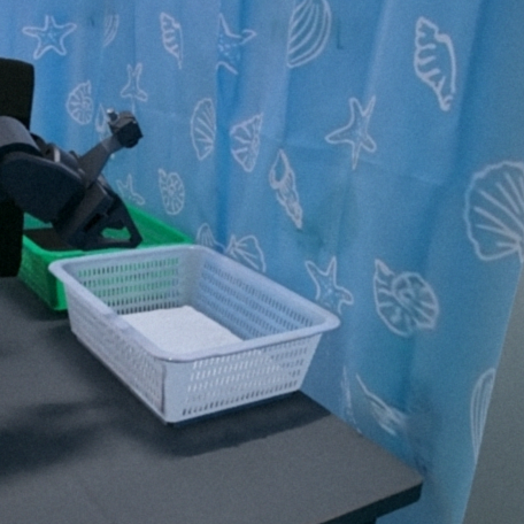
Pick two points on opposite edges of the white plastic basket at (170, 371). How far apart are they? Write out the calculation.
Physical span ≈ 36.7 cm
Opposite edges: (52, 262), (291, 392)
Span in pixels = √((291 - 52)² + (392 - 262)²) = 272 px
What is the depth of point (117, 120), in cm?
71.0
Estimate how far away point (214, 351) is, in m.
0.75
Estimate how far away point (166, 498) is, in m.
0.67
